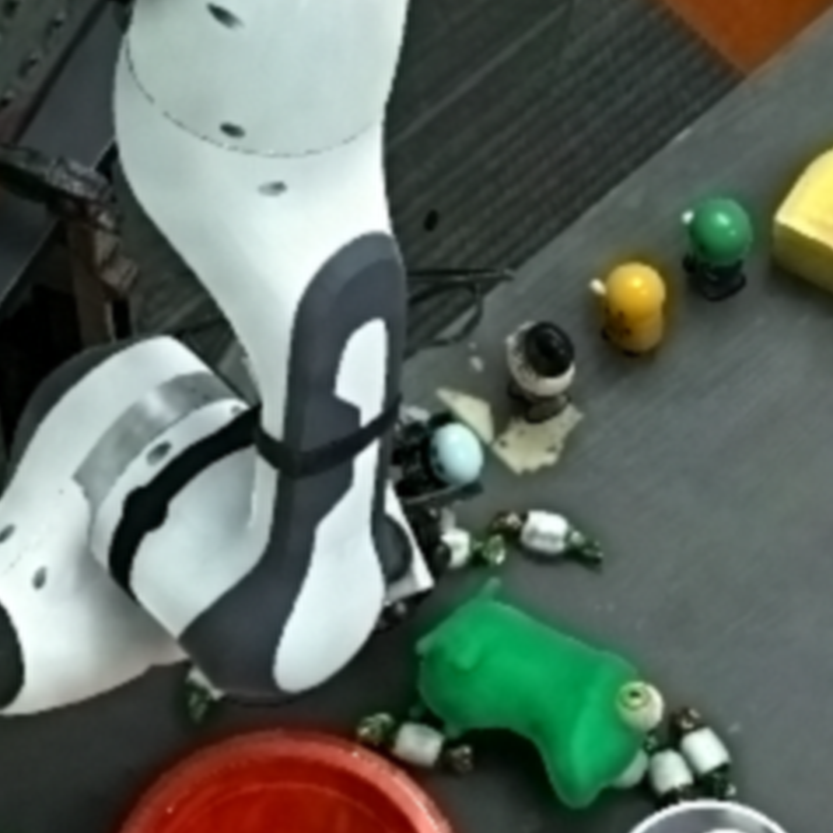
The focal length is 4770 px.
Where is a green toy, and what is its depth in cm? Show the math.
Location: (523, 673)
Endpoints: (431, 633), (644, 769)
Span in the image = sqrt((644 - 431)^2 + (769 - 633)^2) = 253 px
Physical span ≈ 12.7 cm
Distance from the camera = focal length * physical span / span in the image = 4770 * 12.7 / 253 = 239.4 cm
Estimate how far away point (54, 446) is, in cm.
211.4
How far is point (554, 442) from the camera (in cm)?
249.0
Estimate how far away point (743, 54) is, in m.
3.453
